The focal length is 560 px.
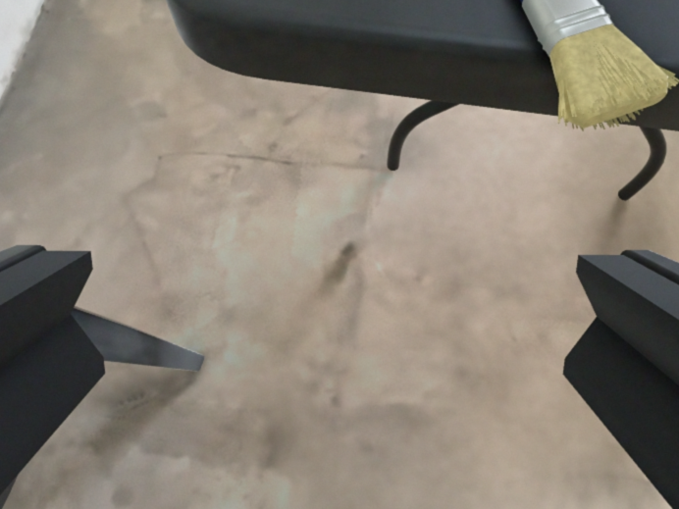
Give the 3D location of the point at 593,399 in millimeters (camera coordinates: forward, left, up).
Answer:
(84, -39, -22)

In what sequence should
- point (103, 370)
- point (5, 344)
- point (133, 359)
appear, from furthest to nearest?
1. point (133, 359)
2. point (103, 370)
3. point (5, 344)

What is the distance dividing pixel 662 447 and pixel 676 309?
1.7 centimetres

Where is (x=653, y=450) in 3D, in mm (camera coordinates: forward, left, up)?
(68, -39, -24)

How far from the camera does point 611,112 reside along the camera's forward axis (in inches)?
8.34

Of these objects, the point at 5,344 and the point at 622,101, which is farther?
the point at 622,101

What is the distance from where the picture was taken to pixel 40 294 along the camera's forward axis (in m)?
0.07

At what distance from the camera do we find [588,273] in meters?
0.09

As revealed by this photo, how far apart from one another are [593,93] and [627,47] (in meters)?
0.03

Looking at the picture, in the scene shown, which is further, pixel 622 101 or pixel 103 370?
pixel 622 101

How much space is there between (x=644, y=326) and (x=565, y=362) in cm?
2.5

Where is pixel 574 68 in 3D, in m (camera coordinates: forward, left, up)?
(0.214, -0.091, 0.072)

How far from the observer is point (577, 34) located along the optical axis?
0.22 metres

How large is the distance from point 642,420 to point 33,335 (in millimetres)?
84

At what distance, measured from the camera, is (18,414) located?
2.87 inches

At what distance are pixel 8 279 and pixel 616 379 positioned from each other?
0.283 feet

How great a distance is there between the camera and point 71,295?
87 mm

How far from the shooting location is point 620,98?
8.15 inches

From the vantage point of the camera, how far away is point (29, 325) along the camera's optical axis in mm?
76

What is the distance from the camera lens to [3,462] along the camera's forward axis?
0.220ft

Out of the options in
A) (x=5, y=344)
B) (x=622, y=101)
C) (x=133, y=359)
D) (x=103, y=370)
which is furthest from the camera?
(x=133, y=359)

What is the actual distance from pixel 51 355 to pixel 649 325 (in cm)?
8.3
